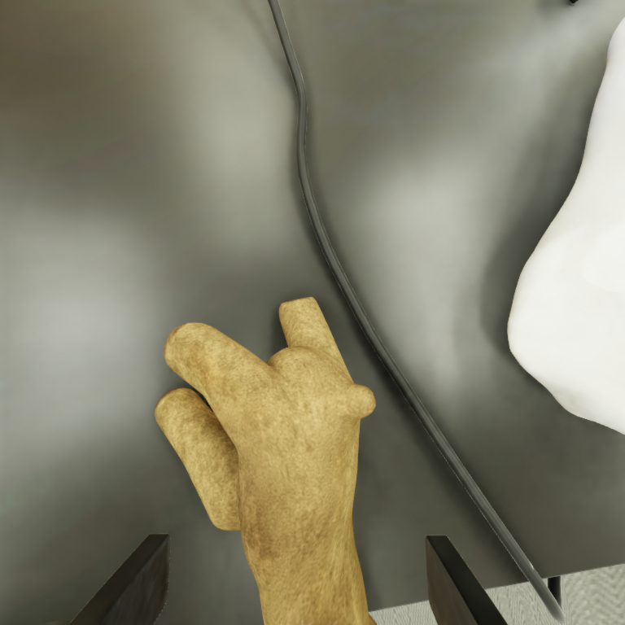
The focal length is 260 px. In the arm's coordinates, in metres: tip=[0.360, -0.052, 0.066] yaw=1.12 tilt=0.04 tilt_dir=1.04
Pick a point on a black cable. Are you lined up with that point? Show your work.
Black cable: pixel (555, 605)
Where the gripper would land: (300, 458)
Gap right in the picture ≈ 0.148 m
Gap up in the picture ≈ -0.077 m
Picture right, in the arm's axes = (cos(yaw), sin(yaw)) = (cos(1.12), sin(1.12)) = (0.436, 0.900)
Picture up, in the arm's axes = (-sin(yaw), cos(yaw)) = (-0.900, 0.436)
Move = gap right · picture right + gap up · picture up = 0.148 · (0.436, 0.900) + (-0.077) · (-0.900, 0.436) = (0.134, 0.100) m
Goal = tip + move = (0.360, -0.052) + (0.134, 0.100) = (0.494, 0.048) m
Length of the move = √(0.134² + 0.100²) = 0.167 m
Lined up (within 0.02 m)? 0.167 ≥ 0.02, so no
